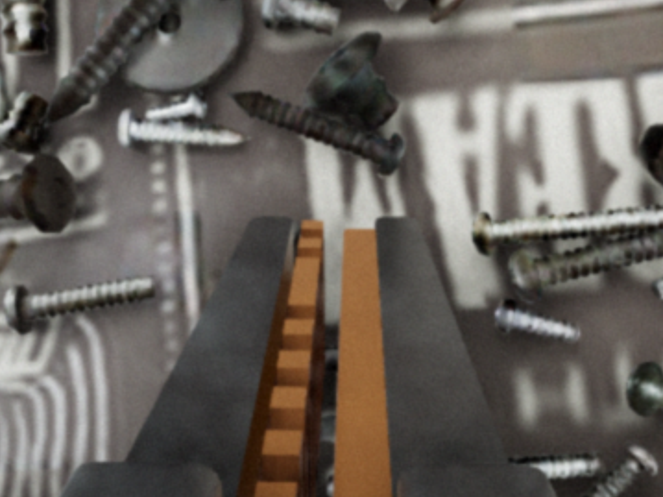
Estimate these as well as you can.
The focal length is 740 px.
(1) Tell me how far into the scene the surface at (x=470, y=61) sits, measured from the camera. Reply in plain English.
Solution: The image puts the surface at (x=470, y=61) at a depth of 82 mm.
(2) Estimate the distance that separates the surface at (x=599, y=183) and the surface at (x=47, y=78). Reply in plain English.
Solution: Taking depth into account, the surface at (x=599, y=183) and the surface at (x=47, y=78) are 63 mm apart.
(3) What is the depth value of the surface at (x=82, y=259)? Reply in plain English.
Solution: Measured from the camera, the surface at (x=82, y=259) is 83 mm away.
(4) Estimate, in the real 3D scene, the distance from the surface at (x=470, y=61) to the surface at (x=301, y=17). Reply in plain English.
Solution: As the crow flies, the surface at (x=470, y=61) to the surface at (x=301, y=17) is 20 mm.
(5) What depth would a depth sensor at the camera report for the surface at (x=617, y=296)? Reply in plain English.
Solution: Measured from the camera, the surface at (x=617, y=296) is 81 mm away.
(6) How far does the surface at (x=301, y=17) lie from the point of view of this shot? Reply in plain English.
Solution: The range from the camera to the surface at (x=301, y=17) is 78 mm.
